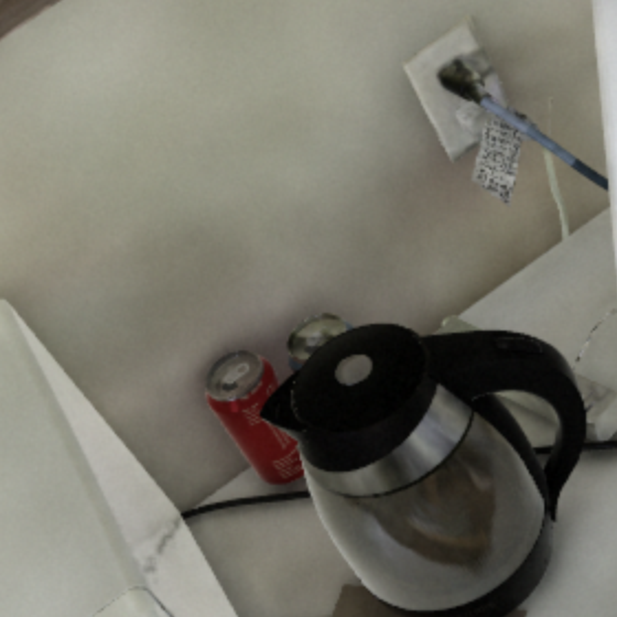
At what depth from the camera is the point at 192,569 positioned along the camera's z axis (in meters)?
1.015

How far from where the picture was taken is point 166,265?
43.64 inches

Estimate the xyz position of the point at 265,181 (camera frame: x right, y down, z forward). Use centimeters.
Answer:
(-3.7, -10.8, 111.1)

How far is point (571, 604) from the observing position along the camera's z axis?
99.1 cm

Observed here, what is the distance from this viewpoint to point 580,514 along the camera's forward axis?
1.043 m

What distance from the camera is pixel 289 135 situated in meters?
1.100

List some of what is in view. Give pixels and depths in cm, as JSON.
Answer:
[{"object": "electric kettle", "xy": [397, 496], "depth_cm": 91.3}]

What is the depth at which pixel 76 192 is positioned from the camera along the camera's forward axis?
104.1cm

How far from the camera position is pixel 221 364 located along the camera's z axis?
1.168 meters

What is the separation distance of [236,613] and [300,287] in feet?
0.940

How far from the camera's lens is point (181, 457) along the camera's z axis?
1.211 meters

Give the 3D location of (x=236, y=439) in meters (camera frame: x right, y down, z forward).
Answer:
(-0.063, 0.115, 1.164)
